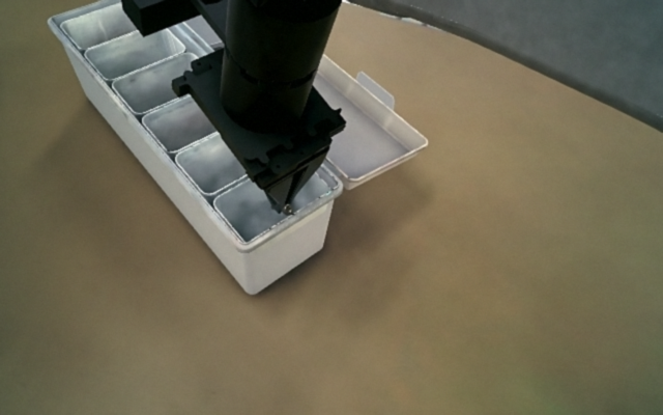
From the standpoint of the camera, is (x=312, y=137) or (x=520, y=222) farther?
(x=520, y=222)

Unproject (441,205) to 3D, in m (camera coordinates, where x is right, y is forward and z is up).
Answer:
(0.122, 0.556, 0.002)

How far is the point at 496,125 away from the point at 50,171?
0.523 m

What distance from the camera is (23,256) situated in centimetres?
47.8

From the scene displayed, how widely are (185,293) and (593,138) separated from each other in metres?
0.524

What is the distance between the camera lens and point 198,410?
411mm

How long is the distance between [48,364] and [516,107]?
1.956ft

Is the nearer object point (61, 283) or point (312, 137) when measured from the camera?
point (312, 137)

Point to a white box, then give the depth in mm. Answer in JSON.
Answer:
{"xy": [366, 140], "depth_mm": 507}

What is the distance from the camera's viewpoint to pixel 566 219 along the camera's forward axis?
1.836ft

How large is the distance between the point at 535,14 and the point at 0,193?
0.545 m

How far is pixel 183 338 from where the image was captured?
444mm

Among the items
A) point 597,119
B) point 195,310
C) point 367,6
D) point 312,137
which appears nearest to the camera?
point 367,6

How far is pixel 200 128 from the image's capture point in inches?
20.46

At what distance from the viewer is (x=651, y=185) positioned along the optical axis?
23.65 inches

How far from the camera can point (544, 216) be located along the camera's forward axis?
1.836 ft

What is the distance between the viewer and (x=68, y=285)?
1.523 ft

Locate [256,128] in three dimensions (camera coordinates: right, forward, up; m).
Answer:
(-0.048, 0.325, 0.051)
